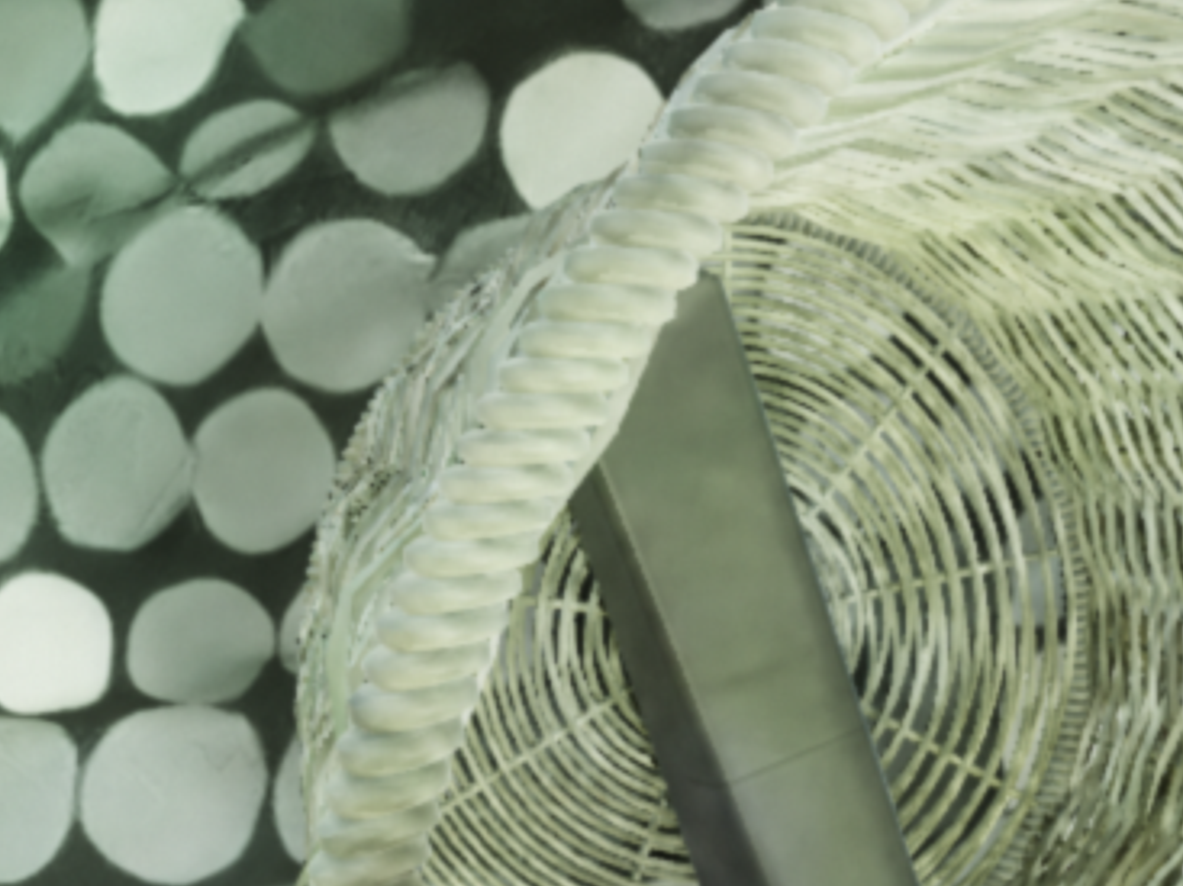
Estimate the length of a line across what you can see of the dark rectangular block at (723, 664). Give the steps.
Real span ≈ 4.7 cm
Edges: (635, 694), (837, 628)
Apparent span = √((837 − 635)² + (694 − 628)²) = 213 px
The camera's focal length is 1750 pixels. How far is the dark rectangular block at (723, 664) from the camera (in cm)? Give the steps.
Distance = focal length × real span / apparent span = 1750 × 4.7 / 213 = 38.6 cm
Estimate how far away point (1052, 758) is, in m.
0.432
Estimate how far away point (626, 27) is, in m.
0.448
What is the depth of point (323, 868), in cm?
12.8
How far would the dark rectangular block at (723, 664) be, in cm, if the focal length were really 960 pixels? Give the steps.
Distance = focal length × real span / apparent span = 960 × 4.7 / 213 = 21.2 cm
